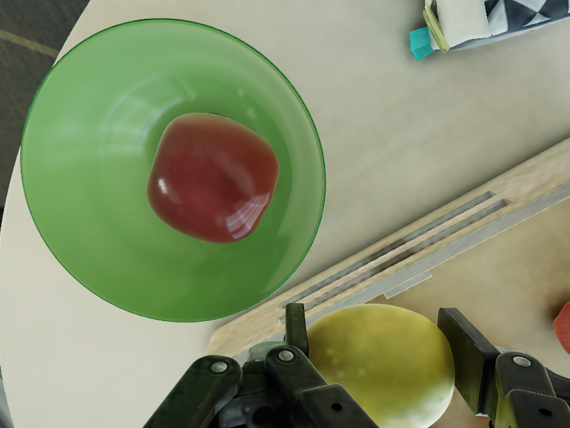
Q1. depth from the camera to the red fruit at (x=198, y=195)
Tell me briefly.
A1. Approximately 0.221m.

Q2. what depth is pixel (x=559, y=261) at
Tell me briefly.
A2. Somewhere near 0.293m.

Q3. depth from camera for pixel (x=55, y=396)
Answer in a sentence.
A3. It's roughly 0.348m from the lens.

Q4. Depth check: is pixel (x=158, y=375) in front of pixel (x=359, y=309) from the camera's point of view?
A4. No.

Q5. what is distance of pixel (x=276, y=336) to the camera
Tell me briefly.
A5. Maybe 0.261m.

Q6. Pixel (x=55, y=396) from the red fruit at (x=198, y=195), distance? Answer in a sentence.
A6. I'd say 0.255m.

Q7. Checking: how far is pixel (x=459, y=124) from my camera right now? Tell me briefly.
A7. Roughly 0.275m from the viewpoint.

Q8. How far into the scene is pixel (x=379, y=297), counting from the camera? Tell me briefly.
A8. Looks like 0.306m.

